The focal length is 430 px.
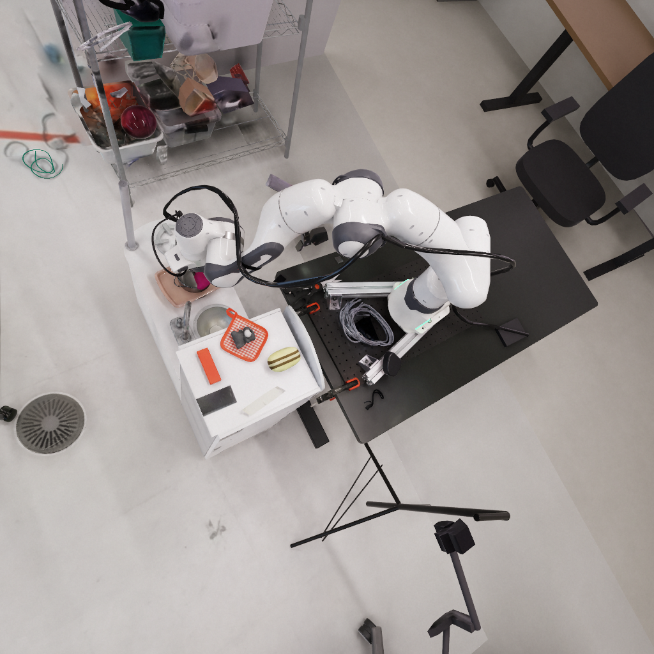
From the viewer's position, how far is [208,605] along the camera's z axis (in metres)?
1.622

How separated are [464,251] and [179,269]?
2.515ft

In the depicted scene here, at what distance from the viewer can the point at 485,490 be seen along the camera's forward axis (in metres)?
2.124

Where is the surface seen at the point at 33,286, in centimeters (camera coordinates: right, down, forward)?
(-122.2, -16.9, 181.0)

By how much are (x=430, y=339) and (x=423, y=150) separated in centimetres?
181.1

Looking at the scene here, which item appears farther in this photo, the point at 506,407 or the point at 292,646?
the point at 506,407

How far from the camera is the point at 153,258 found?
5.067 feet

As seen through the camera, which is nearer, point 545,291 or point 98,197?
point 545,291

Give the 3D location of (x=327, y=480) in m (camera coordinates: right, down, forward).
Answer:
(0.001, 0.673, 1.905)

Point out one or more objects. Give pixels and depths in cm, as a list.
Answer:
- grey cable coil (366,326): 138.6 cm
- red block (209,363): 108.9 cm
- yellow plush (281,356): 111.3 cm

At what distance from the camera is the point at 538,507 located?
2188mm

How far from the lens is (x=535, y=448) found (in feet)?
7.565

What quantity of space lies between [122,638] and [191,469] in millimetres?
588

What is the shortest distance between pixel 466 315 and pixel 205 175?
4.948 feet

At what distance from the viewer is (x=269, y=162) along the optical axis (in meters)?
2.385

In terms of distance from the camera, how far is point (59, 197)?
196.8 centimetres

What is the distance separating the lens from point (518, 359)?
8.111ft

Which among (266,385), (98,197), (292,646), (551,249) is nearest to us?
(266,385)
